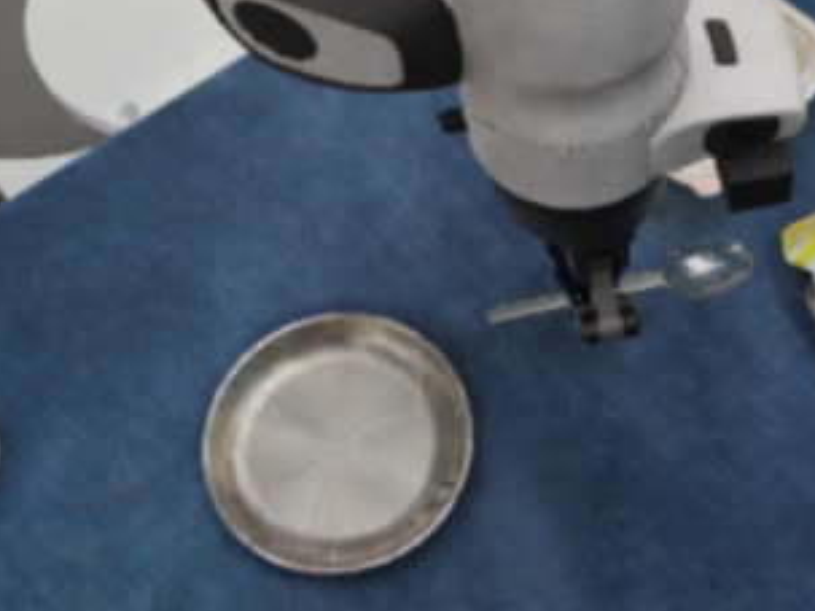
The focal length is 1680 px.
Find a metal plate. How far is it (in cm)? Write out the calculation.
Location: (297, 434)
Opposite edges: (202, 442), (472, 442)
Apparent size = 472 - 202 = 270 px
Physical size: about 13.8 cm
Depth = focal length * physical size / apparent size = 1680 * 13.8 / 270 = 85.9 cm
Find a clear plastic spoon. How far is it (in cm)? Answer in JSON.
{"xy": [679, 273], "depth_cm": 82.7}
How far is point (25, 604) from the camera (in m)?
0.84
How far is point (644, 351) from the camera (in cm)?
87.8
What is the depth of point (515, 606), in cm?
82.4
